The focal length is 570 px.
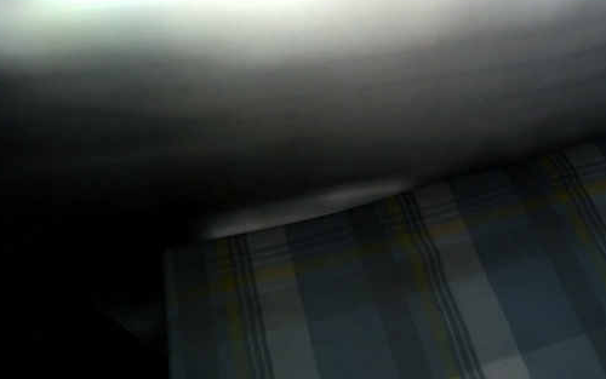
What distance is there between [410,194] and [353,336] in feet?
0.268

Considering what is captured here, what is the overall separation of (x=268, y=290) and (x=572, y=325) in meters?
0.145

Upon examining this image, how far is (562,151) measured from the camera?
0.310m

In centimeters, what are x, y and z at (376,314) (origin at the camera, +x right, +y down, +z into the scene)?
(3.5, 6.0, 27.5)

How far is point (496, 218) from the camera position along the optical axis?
293 millimetres

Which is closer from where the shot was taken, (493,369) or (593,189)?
(493,369)

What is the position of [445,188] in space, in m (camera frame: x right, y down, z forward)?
(0.077, -0.001, 0.305)

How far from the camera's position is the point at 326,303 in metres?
0.280

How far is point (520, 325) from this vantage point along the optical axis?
0.866 ft

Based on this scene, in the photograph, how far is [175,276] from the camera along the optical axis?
29.4cm

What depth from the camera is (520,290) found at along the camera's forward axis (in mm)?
274

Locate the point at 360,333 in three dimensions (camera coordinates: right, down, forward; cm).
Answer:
(2.7, 6.8, 27.1)

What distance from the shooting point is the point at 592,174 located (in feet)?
0.986

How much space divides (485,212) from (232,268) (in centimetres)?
13.4

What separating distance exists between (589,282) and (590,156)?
0.247ft

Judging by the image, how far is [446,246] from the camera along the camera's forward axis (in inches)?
11.26

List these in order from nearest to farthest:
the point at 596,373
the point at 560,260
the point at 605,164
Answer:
the point at 596,373, the point at 560,260, the point at 605,164

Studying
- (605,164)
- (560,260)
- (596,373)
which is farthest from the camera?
(605,164)

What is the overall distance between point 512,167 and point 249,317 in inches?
6.35

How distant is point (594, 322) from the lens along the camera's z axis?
26.2 centimetres

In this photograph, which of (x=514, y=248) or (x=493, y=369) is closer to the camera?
(x=493, y=369)

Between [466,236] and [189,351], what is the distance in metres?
0.145

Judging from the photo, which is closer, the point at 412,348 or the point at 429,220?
the point at 412,348
